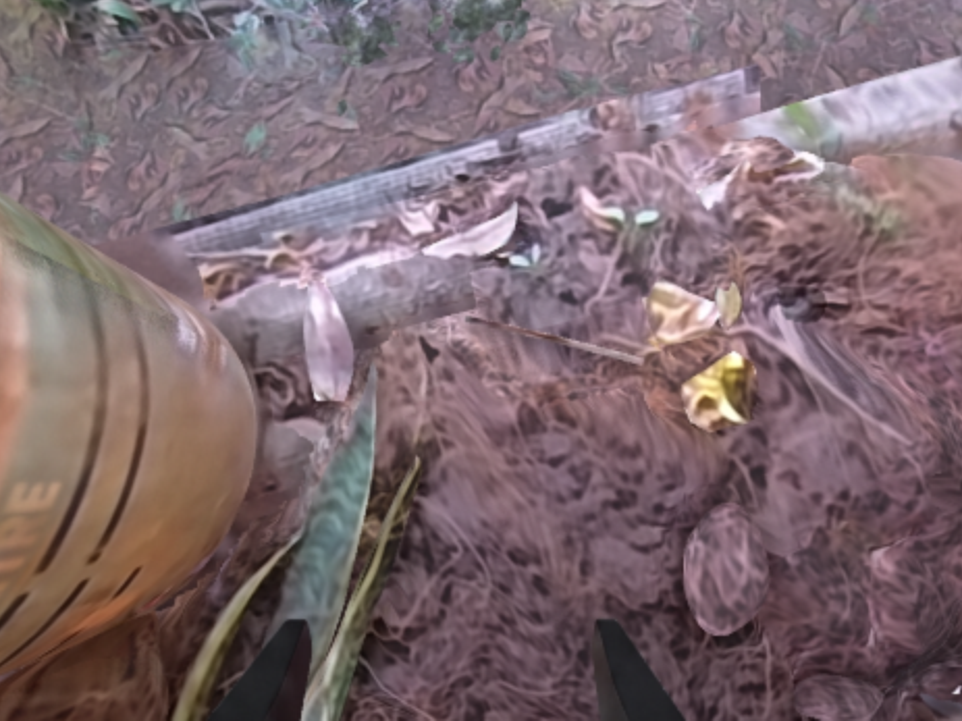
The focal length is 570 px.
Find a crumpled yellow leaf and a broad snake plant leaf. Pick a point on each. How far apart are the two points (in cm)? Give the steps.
Crumpled yellow leaf: at (724, 408), depth: about 25.8 cm
Broad snake plant leaf: at (325, 562), depth: about 26.5 cm
Offset in the image plane: about 19.5 cm
Depth offset = 26.5 - 25.8 = 0.7 cm
Total distance = sqrt(offset in the image plane^2 + depth offset^2) = sqrt(19.5^2 + 0.7^2) = 19.5 cm
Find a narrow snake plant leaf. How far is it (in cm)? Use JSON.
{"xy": [362, 601], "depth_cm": 24.8}
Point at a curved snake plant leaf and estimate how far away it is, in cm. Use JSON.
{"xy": [196, 680], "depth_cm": 24.3}
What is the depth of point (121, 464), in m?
0.185
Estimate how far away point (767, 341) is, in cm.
27.9
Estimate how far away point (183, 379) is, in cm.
22.9
